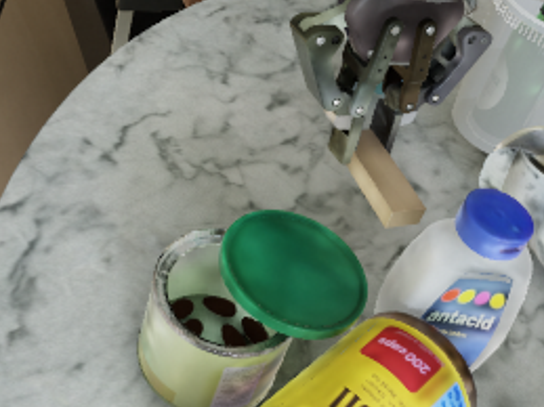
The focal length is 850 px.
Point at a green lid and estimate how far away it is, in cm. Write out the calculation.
Location: (303, 265)
Edge pixels: (223, 239), (363, 309)
Apparent span = sqrt((363 - 223)**2 + (309 - 239)**2) = 157 px
Real span ~ 8.7 cm
Distance from the camera = focal length * real span / apparent span = 850 * 8.7 / 157 = 47.1 cm
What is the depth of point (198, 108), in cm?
67.1
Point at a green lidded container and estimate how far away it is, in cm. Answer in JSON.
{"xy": [250, 368], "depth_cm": 44.3}
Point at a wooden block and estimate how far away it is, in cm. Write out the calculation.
Location: (398, 196)
Edge pixels: (363, 194), (400, 169)
Apparent span = sqrt((400 - 363)**2 + (194 - 169)**2) = 45 px
Real span ~ 2.9 cm
Distance from the camera = focal length * real span / apparent span = 850 * 2.9 / 45 = 54.8 cm
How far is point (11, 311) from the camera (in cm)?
49.0
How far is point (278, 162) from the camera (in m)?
0.645
